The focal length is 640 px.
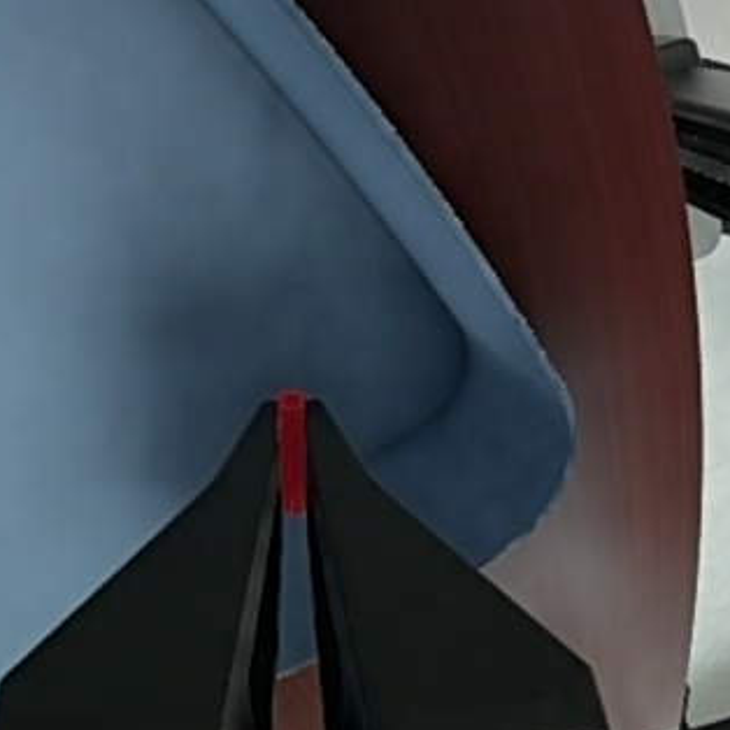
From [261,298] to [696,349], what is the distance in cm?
11.1

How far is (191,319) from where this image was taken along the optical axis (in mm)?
125

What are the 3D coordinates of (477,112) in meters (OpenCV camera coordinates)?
(0.022, -0.049, 0.117)

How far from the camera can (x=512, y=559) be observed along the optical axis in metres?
0.176

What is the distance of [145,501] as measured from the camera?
14.3cm

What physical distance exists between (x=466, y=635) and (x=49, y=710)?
1.35 inches

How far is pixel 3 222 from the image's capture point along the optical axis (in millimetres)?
108

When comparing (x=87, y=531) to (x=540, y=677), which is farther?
(x=87, y=531)

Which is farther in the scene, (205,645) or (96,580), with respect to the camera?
(96,580)

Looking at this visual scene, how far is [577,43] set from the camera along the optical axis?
0.370 ft

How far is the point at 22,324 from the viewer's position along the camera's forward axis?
118mm

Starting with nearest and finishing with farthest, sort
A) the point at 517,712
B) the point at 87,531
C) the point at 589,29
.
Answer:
1. the point at 517,712
2. the point at 589,29
3. the point at 87,531

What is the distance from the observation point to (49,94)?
0.099m

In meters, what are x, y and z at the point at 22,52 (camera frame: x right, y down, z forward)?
(-0.060, -0.057, 0.094)

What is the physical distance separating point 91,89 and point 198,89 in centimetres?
2.0

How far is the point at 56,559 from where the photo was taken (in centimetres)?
14.8

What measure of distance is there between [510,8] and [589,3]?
18 mm

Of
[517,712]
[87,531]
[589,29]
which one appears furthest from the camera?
[87,531]

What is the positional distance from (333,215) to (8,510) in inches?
4.18

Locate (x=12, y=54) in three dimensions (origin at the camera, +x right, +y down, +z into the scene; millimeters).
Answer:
(-62, -57, 94)

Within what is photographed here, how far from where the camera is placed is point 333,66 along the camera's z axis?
0.072m

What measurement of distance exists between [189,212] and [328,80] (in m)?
0.047

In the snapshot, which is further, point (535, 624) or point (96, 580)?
point (96, 580)
